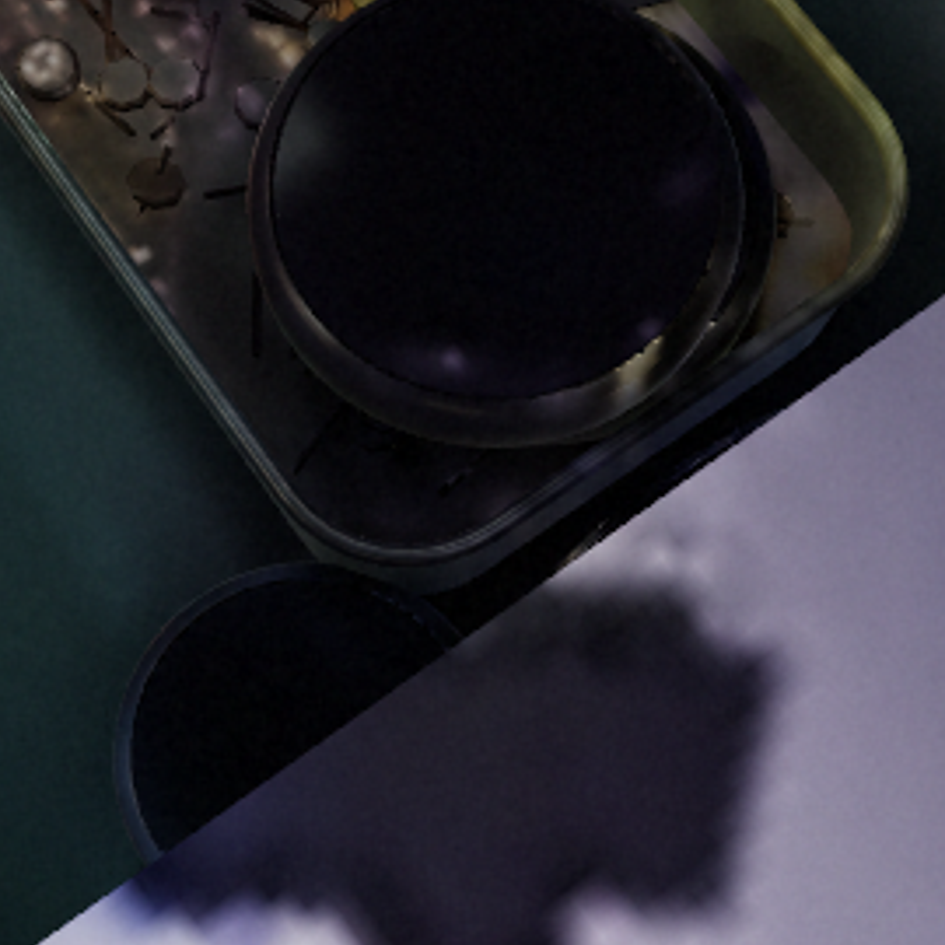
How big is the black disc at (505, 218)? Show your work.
Real span ≈ 3.7 cm
Opposite edges: (322, 35), (668, 381)
Span in pixels = √((668 - 322)² + (381 - 35)²) = 489 px
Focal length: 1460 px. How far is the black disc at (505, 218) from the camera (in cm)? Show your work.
Distance = focal length × real span / span in pixels = 1460 × 3.7 / 489 = 11.0 cm
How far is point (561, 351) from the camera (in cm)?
10.4
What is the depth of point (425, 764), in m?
0.049
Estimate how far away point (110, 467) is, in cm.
13.0
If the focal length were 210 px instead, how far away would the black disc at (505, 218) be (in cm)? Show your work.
Distance = focal length × real span / span in pixels = 210 × 3.7 / 489 = 1.6 cm
